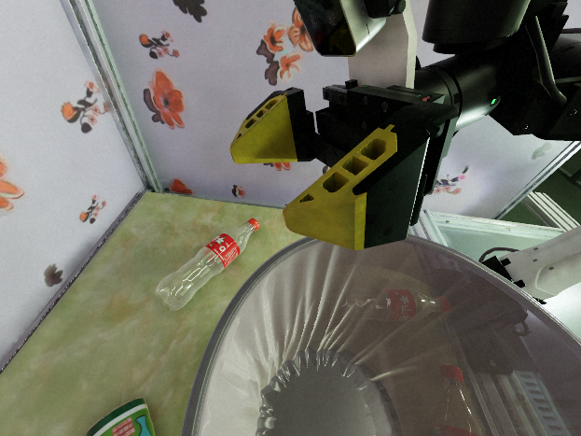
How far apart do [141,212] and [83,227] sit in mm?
117

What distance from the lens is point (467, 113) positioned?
171 mm

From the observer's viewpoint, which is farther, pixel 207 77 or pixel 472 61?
pixel 207 77

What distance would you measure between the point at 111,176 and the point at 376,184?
2.018 feet

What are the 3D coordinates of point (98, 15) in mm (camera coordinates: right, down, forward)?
(-342, -360, 403)

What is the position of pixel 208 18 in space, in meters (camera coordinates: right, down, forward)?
(-0.146, -0.353, 0.403)

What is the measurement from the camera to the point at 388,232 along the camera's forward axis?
11.8 cm

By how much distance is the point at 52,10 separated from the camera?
1.170 feet

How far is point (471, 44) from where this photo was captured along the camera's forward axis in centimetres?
15.3

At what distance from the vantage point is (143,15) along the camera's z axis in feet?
1.319

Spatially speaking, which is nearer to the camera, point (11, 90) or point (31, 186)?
point (11, 90)

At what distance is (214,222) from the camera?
0.559 metres

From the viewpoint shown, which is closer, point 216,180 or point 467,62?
point 467,62

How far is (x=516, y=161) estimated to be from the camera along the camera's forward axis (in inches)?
22.45

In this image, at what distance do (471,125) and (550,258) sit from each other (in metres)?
0.332

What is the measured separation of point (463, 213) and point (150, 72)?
884 mm

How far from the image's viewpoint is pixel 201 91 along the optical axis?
487 mm

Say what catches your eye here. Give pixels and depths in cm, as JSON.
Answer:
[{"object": "clear plastic bottle", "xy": [182, 283], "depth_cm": 38.6}]
